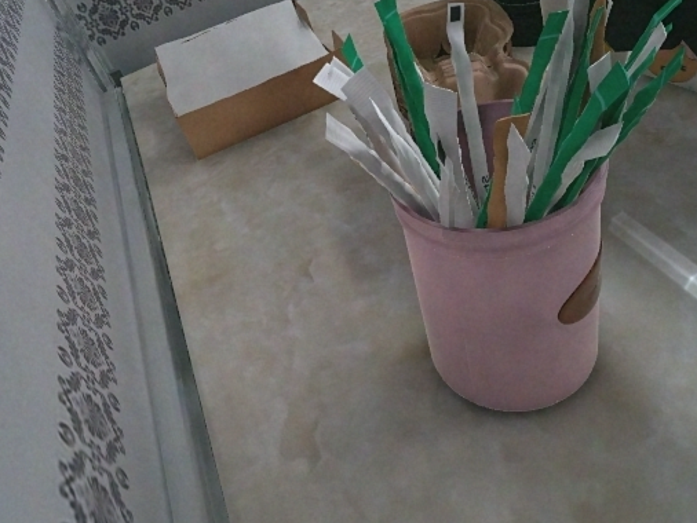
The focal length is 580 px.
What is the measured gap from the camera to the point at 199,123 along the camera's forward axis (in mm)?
633

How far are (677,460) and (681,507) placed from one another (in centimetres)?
2.5

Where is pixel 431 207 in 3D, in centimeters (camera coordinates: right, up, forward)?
(3.7, 2.5, 26.3)

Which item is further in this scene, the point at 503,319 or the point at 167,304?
the point at 167,304

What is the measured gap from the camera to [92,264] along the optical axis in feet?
1.589

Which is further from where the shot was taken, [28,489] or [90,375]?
[90,375]

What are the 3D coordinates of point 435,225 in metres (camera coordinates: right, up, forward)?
(0.039, 0.017, 0.263)

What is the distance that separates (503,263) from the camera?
26.8 cm

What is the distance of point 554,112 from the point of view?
0.266m

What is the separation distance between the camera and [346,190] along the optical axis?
55.2 cm

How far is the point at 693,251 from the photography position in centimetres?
40.7

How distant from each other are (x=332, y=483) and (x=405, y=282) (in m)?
0.163

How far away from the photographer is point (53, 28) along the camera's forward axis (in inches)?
32.04

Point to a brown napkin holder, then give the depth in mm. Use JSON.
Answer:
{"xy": [208, 130], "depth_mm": 642}

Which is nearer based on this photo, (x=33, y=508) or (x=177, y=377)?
(x=33, y=508)

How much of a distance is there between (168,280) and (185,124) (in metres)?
0.183

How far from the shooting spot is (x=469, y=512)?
0.326m

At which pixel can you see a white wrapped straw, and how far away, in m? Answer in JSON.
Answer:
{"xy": [553, 123], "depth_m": 0.270}

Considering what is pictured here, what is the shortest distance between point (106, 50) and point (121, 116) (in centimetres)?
17.5
